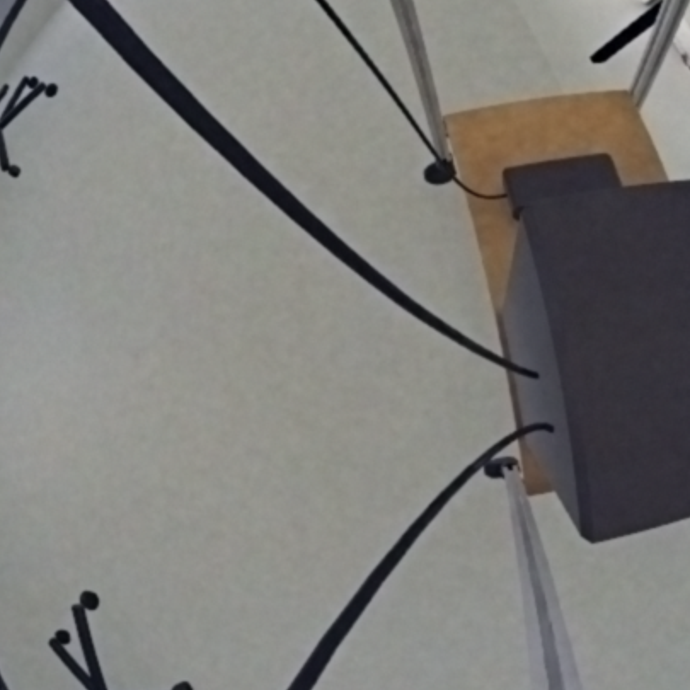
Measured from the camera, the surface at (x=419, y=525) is 118 mm away.
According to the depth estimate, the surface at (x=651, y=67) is 331 mm from the camera.
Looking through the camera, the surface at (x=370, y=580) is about 94 mm away.
